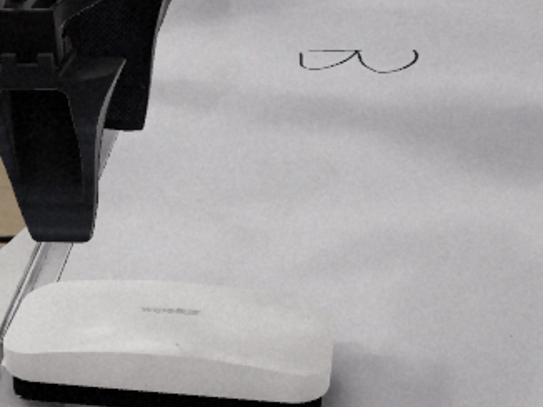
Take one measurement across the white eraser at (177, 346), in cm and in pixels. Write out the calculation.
Actual size ~ 12.9 cm
Edge pixels: (6, 332), (331, 360)
Apparent size = sqrt((331 - 6)**2 + (360 - 332)**2) = 326 px
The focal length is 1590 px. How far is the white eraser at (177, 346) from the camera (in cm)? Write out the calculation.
Distance = focal length * actual size / apparent size = 1590 * 12.9 / 326 = 62.9 cm
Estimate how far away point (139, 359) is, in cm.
60.9
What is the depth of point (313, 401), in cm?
61.2
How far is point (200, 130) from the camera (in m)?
0.875
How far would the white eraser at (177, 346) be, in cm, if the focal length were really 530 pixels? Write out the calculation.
Distance = focal length * actual size / apparent size = 530 * 12.9 / 326 = 21.0 cm
